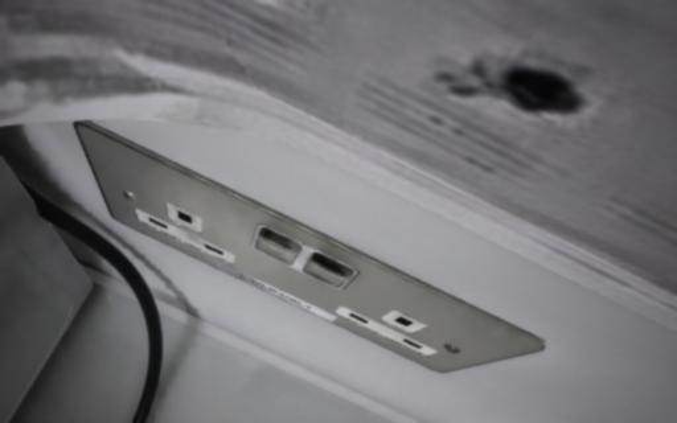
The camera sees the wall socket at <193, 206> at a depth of 19.0 cm.
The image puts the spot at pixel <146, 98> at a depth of 11.9 cm.
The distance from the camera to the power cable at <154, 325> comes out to 31.4 cm.
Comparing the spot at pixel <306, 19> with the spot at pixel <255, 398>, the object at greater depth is the spot at pixel <255, 398>.
